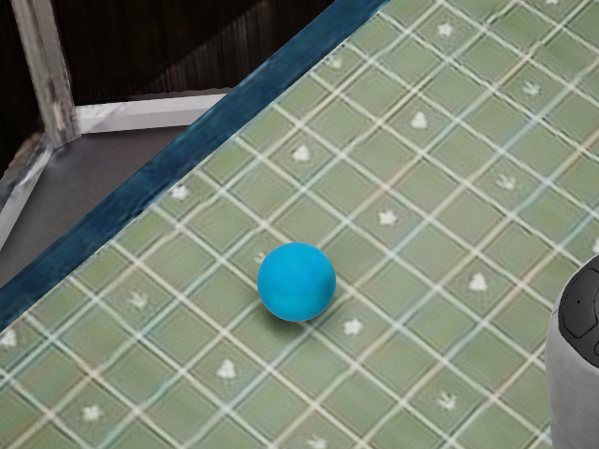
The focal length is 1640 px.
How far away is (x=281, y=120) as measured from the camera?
1439mm

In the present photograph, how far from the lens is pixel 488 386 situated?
1.282 m

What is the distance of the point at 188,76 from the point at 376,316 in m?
1.010

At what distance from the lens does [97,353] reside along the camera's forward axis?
51.71 inches

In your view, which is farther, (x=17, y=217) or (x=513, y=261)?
(x=17, y=217)

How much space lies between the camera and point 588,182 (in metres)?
1.388

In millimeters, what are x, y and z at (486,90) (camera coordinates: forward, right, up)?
(1449, 165, 119)

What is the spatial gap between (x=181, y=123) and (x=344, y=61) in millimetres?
885

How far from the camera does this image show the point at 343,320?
132.1 centimetres

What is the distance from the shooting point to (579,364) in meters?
0.729

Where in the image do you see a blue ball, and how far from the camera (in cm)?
(300, 273), 127.6 cm

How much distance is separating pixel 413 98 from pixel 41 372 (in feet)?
1.338

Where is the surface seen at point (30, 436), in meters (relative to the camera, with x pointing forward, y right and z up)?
(1.274, -0.209, -0.165)

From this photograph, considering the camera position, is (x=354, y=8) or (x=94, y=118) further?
(x=94, y=118)

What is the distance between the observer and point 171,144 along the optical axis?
1430 millimetres

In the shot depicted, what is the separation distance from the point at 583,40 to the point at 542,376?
0.350m

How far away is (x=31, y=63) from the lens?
2.188 metres
